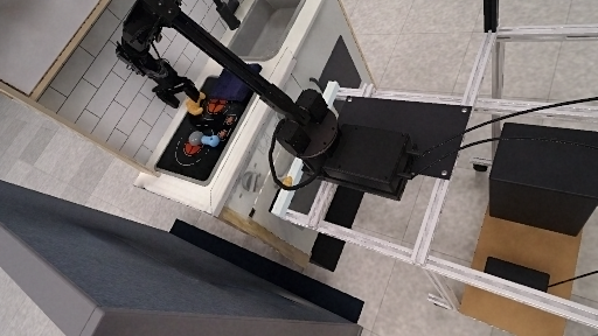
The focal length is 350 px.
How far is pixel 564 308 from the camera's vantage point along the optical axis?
1.423 ft

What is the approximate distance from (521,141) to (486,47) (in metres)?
0.289

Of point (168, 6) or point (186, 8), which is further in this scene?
point (186, 8)

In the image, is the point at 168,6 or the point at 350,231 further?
the point at 350,231

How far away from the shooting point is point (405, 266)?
112.6 cm

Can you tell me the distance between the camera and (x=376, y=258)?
1179 millimetres

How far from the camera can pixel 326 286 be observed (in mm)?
1195

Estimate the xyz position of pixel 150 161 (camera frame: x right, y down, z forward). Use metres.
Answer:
(-0.359, -0.015, 0.837)

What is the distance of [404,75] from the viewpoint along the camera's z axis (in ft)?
4.836

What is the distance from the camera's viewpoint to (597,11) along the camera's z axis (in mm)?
1231

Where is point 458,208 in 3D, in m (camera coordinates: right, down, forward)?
(0.521, 0.132, 1.136)

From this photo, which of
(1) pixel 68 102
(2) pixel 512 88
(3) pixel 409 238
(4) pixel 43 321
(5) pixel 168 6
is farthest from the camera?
(4) pixel 43 321

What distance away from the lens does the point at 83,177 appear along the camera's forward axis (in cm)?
222.0

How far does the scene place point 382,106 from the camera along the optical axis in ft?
2.159

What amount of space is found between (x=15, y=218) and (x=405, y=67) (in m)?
1.401

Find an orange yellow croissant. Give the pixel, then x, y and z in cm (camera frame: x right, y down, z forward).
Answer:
(192,109), at (-25.3, -14.0, 82.2)

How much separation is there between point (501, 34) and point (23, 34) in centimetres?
81.9

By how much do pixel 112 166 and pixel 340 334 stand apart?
1.786 m
